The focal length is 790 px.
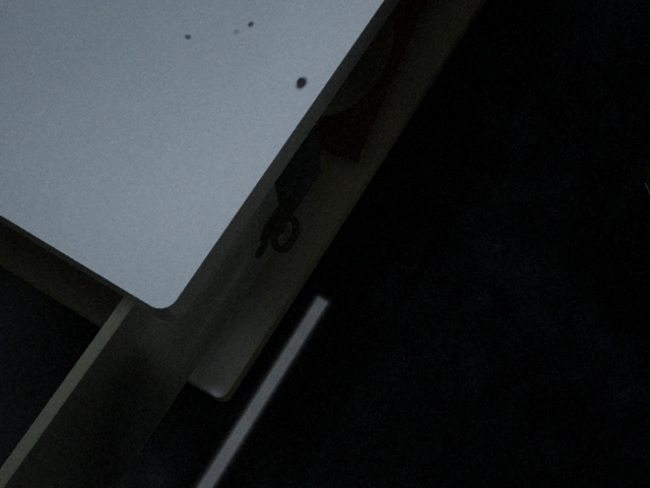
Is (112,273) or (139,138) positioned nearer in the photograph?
(112,273)

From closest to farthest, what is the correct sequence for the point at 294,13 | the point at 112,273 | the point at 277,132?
1. the point at 112,273
2. the point at 277,132
3. the point at 294,13

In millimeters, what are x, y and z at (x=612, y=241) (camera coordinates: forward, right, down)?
(949, 344, -3)

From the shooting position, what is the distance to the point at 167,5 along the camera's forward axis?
26.98 inches

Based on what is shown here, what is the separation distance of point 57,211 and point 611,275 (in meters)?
0.67

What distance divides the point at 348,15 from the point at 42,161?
0.28 m

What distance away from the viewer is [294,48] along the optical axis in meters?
0.67

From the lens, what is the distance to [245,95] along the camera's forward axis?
650mm

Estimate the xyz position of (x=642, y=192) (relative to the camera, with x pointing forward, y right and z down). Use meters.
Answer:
(0.844, 0.338, -0.055)

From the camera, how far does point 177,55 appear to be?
0.67m

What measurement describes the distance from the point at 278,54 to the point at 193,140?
10.5cm

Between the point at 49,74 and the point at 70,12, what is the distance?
0.06 metres

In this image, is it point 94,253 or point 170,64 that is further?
point 170,64

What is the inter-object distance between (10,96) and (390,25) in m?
0.54

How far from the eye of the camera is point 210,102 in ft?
2.13

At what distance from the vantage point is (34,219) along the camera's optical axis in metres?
0.61

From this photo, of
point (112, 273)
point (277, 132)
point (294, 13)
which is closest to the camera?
point (112, 273)

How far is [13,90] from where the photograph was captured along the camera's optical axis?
65.9 centimetres

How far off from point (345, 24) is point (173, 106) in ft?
0.53

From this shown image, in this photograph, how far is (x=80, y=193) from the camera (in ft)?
2.04

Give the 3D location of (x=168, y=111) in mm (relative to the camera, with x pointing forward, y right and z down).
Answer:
(647, -128, -108)

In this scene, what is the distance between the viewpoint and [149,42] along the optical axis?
67.2 cm

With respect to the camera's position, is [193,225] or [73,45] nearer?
[193,225]
